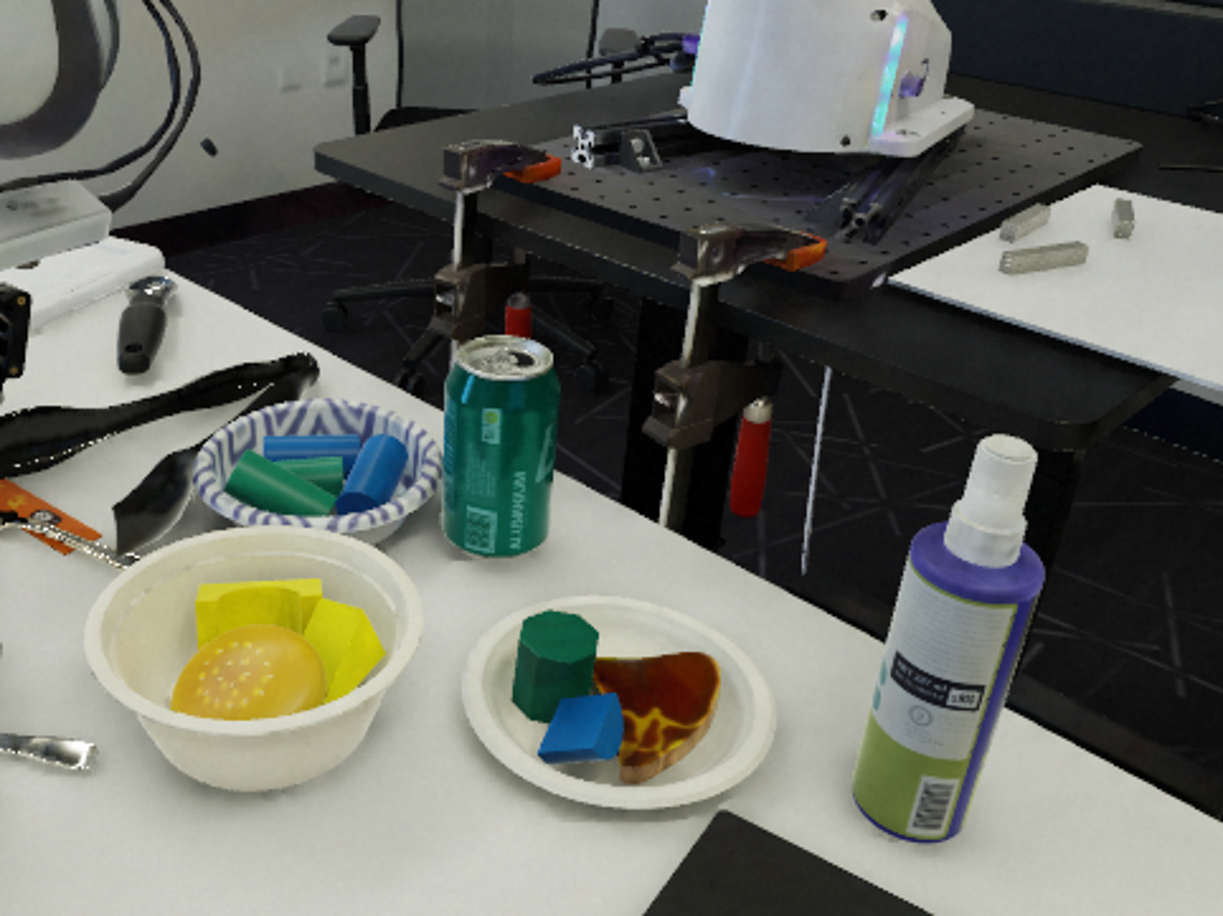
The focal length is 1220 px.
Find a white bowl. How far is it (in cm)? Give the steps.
Position in the image: (138, 625)
Edges: (152, 739), (367, 543)
Apparent size = sqrt((367 - 152)^2 + (739 - 543)^2) = 291 px
True size: about 14.3 cm
Depth = focal length * true size / apparent size = 1220 * 14.3 / 291 = 60.0 cm
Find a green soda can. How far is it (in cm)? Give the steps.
Position in the image: (478, 427)
Edges: (497, 560), (504, 335)
Apparent size = sqrt((504 - 497)^2 + (560 - 335)^2) = 225 px
True size: about 12.9 cm
Depth = focal length * true size / apparent size = 1220 * 12.9 / 225 = 69.9 cm
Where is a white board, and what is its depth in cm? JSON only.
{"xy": [1168, 298], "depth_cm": 68.8}
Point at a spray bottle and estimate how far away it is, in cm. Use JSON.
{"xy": [929, 734], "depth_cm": 50.3}
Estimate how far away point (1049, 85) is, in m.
1.183
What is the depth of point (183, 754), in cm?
53.2
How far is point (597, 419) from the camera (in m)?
2.469
